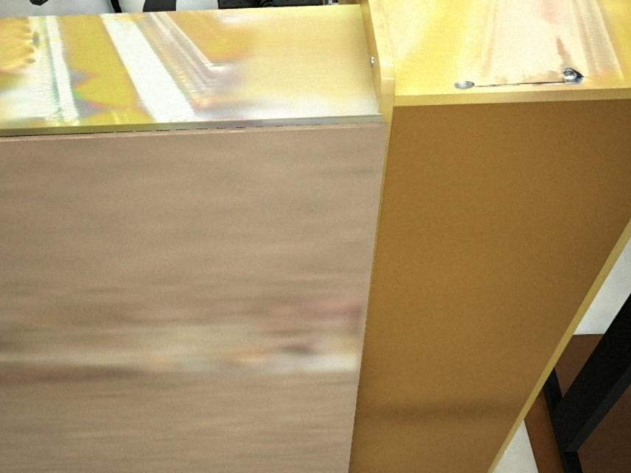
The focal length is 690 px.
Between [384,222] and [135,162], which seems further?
[384,222]

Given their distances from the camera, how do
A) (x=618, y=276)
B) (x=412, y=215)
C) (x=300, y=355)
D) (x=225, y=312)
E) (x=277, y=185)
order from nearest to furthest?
1. (x=277, y=185)
2. (x=412, y=215)
3. (x=225, y=312)
4. (x=300, y=355)
5. (x=618, y=276)

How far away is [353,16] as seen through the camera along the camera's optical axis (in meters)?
0.669

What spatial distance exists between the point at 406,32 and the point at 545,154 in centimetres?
16.7

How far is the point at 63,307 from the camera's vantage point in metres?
0.778

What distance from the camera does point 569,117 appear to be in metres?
0.602

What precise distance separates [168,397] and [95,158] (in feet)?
1.556

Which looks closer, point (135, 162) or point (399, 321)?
point (135, 162)

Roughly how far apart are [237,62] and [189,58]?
0.044 meters

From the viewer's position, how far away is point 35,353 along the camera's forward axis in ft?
2.807

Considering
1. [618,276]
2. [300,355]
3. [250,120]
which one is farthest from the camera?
[618,276]

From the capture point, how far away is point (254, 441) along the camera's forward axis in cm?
111.0

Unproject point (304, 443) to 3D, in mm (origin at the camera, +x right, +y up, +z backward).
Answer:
(-18, -337, -1127)

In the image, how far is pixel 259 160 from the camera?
61.1 cm

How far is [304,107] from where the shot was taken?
58.9cm

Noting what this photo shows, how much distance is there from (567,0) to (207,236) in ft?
1.337

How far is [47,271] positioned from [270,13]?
0.351 meters

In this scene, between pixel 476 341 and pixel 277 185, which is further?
pixel 476 341

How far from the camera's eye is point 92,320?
802 millimetres

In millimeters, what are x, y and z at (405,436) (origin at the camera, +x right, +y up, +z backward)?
(146, -328, -1142)

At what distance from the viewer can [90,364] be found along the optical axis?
885 millimetres

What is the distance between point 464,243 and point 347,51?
0.786ft

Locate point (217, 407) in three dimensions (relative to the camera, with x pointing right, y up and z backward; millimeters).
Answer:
(-142, -249, -1004)
